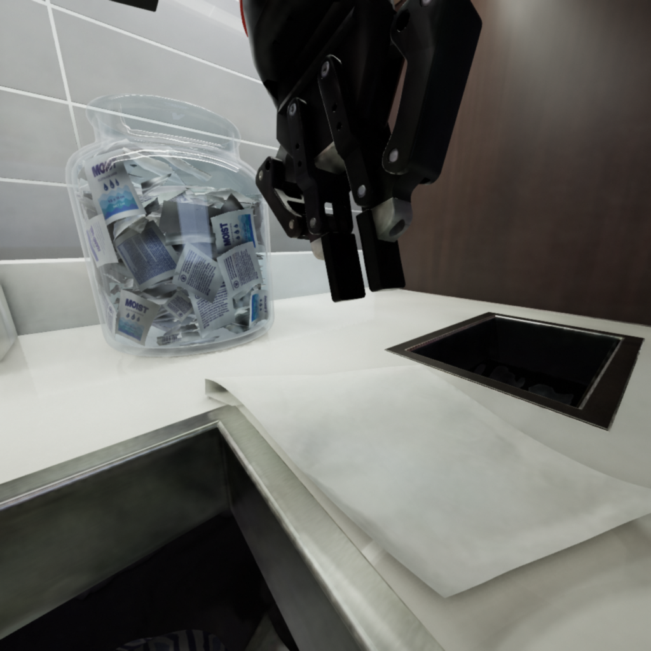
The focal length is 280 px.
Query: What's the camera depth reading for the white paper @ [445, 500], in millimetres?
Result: 129
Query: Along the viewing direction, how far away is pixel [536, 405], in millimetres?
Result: 212
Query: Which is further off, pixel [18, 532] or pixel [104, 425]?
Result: pixel [104, 425]
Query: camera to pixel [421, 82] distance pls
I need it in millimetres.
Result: 99
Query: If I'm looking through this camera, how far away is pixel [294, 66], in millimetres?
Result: 145
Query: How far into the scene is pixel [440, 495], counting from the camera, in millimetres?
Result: 132
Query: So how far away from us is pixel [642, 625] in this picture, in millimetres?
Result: 90
